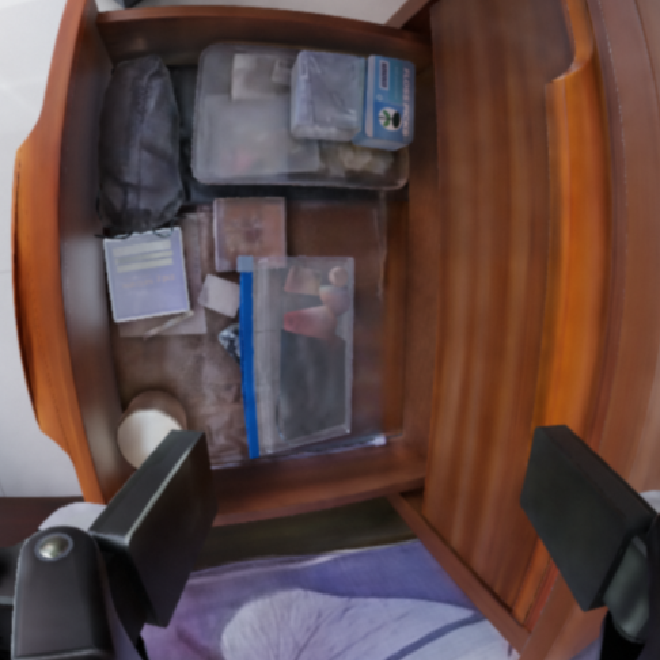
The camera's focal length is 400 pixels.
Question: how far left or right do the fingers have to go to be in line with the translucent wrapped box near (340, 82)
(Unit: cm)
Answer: Left 1 cm

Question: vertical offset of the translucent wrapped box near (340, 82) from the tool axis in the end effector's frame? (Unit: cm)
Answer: Up 19 cm

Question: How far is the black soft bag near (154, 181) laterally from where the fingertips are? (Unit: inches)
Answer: Left 7 in

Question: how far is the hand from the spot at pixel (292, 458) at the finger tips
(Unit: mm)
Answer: Approximately 348 mm

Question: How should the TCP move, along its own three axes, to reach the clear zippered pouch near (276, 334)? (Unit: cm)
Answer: Left 7 cm, then down 4 cm, then forward 27 cm

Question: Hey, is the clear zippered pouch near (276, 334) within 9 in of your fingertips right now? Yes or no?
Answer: No

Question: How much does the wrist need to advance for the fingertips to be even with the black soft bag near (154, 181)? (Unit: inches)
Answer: Approximately 9 in

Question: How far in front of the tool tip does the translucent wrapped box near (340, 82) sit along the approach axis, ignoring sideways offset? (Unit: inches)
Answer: Approximately 10 in

